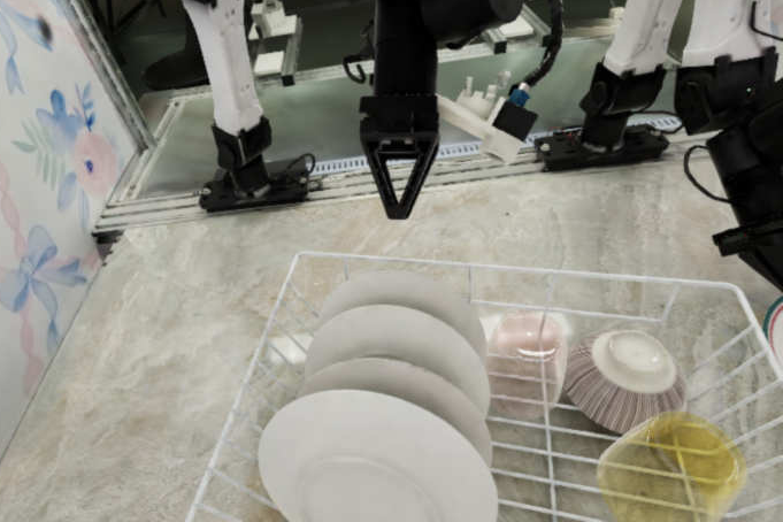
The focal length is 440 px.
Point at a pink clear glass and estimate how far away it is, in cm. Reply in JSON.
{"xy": [522, 359], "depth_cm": 38.6}
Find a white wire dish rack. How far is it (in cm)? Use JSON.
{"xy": [217, 450], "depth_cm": 36.9}
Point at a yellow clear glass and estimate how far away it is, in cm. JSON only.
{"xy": [703, 473], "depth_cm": 30.9}
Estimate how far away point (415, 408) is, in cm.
31.1
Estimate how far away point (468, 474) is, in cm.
31.2
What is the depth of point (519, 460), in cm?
43.7
